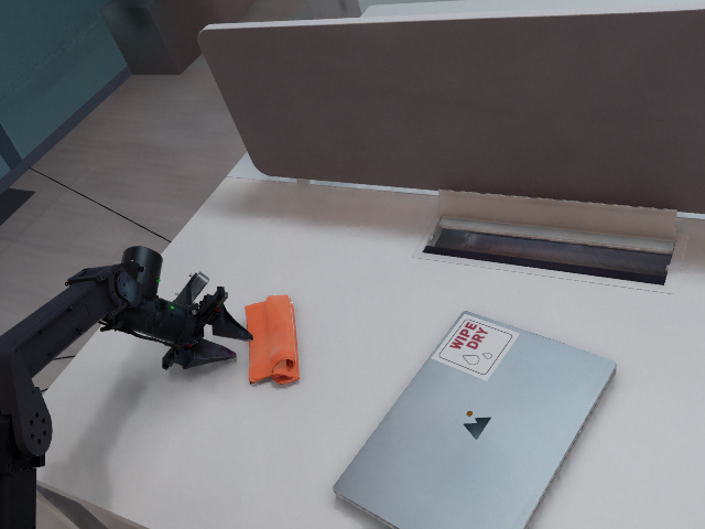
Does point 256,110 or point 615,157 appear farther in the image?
point 256,110

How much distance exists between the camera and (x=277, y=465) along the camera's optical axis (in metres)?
0.981

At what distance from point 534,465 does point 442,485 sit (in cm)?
11.1

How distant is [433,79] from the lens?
1.107 meters

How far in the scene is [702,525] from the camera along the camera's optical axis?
0.780 m

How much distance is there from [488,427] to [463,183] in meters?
0.470

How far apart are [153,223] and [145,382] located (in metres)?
1.788

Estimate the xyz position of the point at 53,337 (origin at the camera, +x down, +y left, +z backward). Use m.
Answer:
(0.085, 0.346, -0.841)

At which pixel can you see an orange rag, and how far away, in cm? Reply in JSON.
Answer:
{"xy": [278, 341], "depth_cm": 109.6}

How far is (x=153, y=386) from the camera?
1151 millimetres

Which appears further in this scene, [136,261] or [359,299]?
[359,299]

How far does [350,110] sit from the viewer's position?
1228mm

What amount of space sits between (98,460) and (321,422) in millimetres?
344

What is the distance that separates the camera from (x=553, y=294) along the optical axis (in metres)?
1.063

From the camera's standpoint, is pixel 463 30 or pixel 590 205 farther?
pixel 590 205

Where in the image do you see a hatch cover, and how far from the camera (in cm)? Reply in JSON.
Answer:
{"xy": [628, 228], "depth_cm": 109.6}

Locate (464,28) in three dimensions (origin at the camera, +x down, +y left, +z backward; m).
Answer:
(-0.329, -0.156, -1.020)

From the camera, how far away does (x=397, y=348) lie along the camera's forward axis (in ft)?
3.510

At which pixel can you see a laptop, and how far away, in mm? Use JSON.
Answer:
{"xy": [464, 435], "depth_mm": 909}

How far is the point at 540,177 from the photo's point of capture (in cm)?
115.3
